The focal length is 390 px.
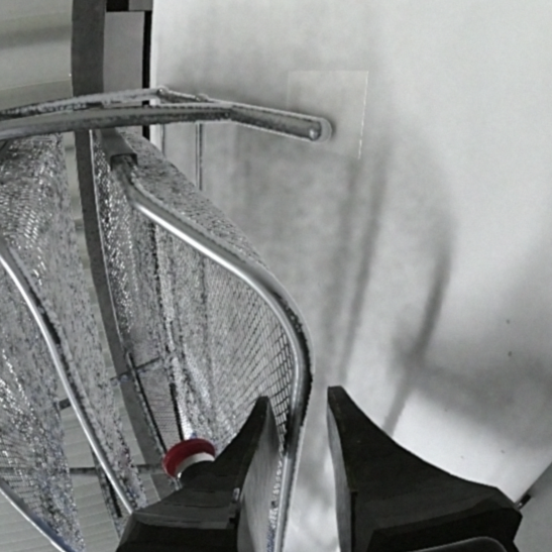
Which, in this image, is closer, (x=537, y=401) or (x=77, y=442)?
(x=537, y=401)

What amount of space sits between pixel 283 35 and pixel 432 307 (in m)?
0.130

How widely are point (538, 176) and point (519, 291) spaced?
2.8cm

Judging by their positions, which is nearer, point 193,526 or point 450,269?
point 193,526

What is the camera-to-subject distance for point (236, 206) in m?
0.230

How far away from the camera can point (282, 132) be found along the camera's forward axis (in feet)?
0.472

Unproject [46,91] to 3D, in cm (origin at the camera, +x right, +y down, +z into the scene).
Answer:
(-57.6, -45.1, 77.6)

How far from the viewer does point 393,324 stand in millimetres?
128

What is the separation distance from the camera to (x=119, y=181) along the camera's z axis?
0.111m

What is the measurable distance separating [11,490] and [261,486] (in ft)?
0.426

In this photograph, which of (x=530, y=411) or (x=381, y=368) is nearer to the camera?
(x=530, y=411)

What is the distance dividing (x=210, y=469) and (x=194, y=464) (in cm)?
16.3

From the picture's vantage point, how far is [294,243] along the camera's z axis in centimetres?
17.7

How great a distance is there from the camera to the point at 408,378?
125 millimetres

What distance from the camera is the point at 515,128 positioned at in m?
0.074

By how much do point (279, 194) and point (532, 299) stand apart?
0.126m

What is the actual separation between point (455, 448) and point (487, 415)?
0.82 inches

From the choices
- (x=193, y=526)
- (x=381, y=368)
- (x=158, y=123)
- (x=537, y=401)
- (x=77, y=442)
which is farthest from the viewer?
(x=77, y=442)

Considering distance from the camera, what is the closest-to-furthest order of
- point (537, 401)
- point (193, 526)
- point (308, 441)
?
point (193, 526), point (537, 401), point (308, 441)

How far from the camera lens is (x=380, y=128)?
11.3cm

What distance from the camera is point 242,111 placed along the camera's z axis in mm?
158

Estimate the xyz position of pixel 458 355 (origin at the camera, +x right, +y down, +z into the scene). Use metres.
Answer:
(0.053, 0.024, 0.104)

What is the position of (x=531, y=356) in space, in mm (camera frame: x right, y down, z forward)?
(63, 21, 81)
